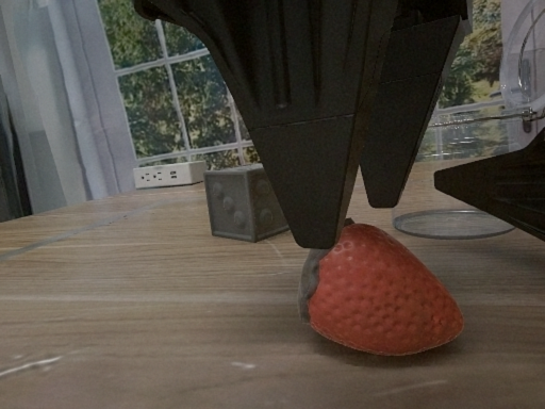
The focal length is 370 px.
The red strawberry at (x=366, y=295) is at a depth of 11.3 cm.
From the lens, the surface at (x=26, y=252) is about 33.2 cm away.
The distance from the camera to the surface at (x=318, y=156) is 8.7 cm.
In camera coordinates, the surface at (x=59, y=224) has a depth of 47.3 cm.
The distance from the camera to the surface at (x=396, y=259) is 11.8 cm.
